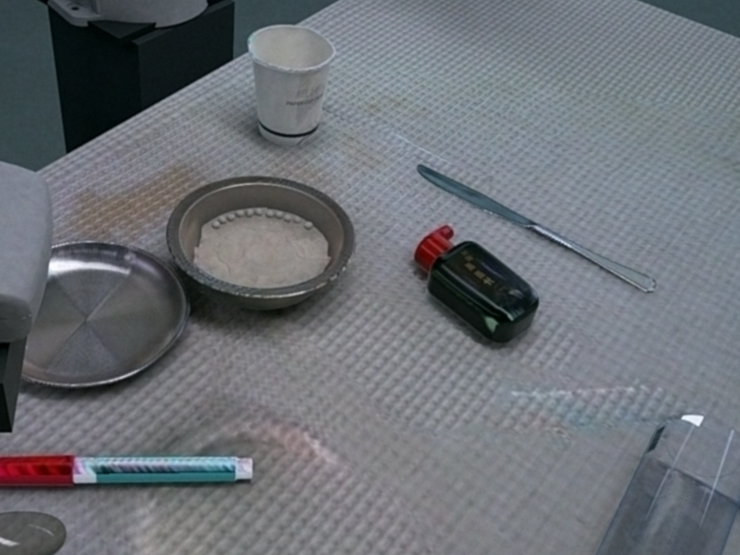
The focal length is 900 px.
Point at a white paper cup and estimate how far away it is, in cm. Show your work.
Location: (286, 96)
Endpoints: (288, 24), (305, 143)
Apparent size = sqrt((305 - 288)**2 + (143 - 24)**2) = 120 px
Real size ~ 10.2 cm
Distance from the camera = focal length * real size / apparent size = 900 * 10.2 / 120 = 76.5 cm
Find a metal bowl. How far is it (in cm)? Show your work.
Location: (189, 227)
Endpoints: (167, 242), (356, 242)
Apparent size = 356 - 167 = 189 px
Real size ~ 13.4 cm
Distance from the camera = focal length * real size / apparent size = 900 * 13.4 / 189 = 63.8 cm
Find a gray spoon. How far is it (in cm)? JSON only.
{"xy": [8, 539], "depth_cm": 42.4}
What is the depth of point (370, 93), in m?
0.867
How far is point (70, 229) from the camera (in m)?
0.686
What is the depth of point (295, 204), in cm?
69.6
